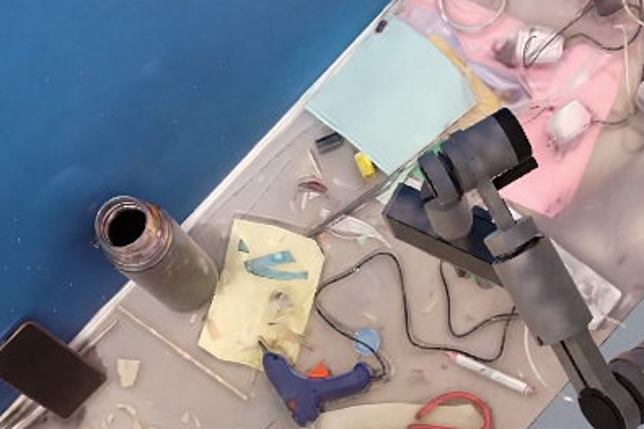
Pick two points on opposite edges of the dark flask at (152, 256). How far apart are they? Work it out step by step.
Physical size ≈ 8.3 cm
Edge pixels: (131, 280), (180, 227)
Size in pixels = √((180 − 131)² + (280 − 227)²) = 72 px
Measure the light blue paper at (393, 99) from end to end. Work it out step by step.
Physical size ≈ 17.1 cm
Edge pixels: (353, 143), (438, 50)
Size in pixels = √((438 − 353)² + (143 − 50)²) = 126 px
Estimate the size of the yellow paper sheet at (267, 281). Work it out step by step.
Physical size ≈ 18.1 cm
Edge pixels: (245, 363), (283, 228)
Size in pixels = √((283 − 245)² + (363 − 228)²) = 140 px
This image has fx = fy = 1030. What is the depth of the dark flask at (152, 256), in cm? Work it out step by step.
Distance = focal length × physical size ÷ size in pixels = 1030 × 8.3 ÷ 72 = 118.7 cm
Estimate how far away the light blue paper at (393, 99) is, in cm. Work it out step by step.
Distance = focal length × physical size ÷ size in pixels = 1030 × 17.1 ÷ 126 = 139.8 cm
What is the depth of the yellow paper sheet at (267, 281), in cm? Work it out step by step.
Distance = focal length × physical size ÷ size in pixels = 1030 × 18.1 ÷ 140 = 133.2 cm
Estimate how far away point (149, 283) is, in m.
1.189
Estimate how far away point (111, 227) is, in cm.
117.5
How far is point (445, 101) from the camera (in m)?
1.344
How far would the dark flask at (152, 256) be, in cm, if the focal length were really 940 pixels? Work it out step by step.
Distance = focal length × physical size ÷ size in pixels = 940 × 8.3 ÷ 72 = 108.4 cm
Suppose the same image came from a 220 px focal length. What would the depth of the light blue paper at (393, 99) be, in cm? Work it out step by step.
Distance = focal length × physical size ÷ size in pixels = 220 × 17.1 ÷ 126 = 29.9 cm
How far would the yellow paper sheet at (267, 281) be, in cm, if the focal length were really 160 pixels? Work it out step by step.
Distance = focal length × physical size ÷ size in pixels = 160 × 18.1 ÷ 140 = 20.7 cm
